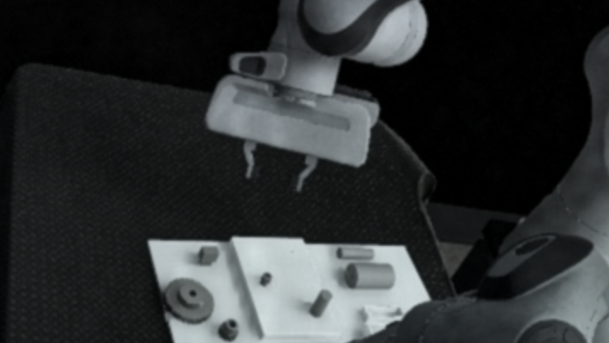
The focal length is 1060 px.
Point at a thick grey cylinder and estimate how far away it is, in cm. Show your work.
Position in the image: (353, 275)
Opposite edges: (345, 276), (395, 276)
Size in the image = 395 − 345 = 50 px
Physical size ≈ 6.6 cm
Distance from the camera = focal length × physical size / size in the image = 1060 × 6.6 / 50 = 139.9 cm
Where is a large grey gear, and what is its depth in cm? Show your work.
Position in the image: (179, 302)
Opposite edges: (169, 283), (206, 319)
Size in the image = √((206 − 169)² + (319 − 283)²) = 52 px
Physical size ≈ 6.2 cm
Distance from the camera = focal length × physical size / size in the image = 1060 × 6.2 / 52 = 126.4 cm
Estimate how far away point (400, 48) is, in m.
1.20
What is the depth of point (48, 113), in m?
1.49
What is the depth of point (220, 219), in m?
1.43
